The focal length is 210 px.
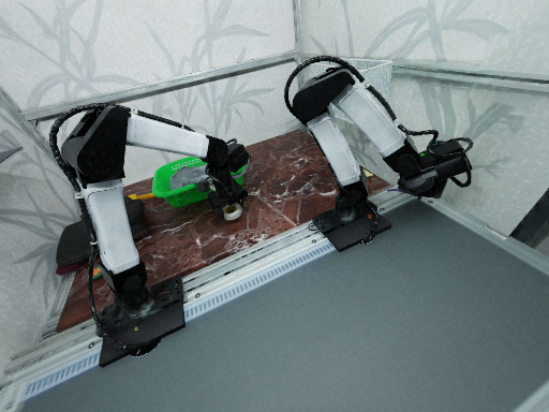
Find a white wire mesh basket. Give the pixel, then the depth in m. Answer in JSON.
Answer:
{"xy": [365, 60], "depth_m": 0.727}

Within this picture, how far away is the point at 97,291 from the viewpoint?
62.1 centimetres

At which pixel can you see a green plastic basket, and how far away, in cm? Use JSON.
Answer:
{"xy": [159, 186], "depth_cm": 86.3}

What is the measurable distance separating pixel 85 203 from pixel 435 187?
2.569 ft

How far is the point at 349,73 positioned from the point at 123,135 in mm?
411

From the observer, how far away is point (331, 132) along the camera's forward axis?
0.486m

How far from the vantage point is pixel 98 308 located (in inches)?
22.75

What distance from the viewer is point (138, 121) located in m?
0.386

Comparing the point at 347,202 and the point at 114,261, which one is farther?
the point at 347,202

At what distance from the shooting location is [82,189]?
1.218 feet

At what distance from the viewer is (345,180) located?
54.9 cm

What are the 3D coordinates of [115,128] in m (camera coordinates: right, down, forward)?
(-0.261, -0.127, 0.349)

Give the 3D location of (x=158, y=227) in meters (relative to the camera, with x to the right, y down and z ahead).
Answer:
(-0.433, 0.082, 0.794)

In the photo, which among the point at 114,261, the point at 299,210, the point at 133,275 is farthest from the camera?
the point at 299,210

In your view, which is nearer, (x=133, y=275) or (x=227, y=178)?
(x=133, y=275)

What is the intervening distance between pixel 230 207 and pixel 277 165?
0.361 meters

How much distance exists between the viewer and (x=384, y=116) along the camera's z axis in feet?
1.439

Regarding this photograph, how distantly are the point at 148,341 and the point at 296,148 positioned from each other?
0.957 m

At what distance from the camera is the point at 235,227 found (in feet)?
2.402

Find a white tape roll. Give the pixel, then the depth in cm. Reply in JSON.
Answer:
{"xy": [232, 216], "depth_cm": 71.0}
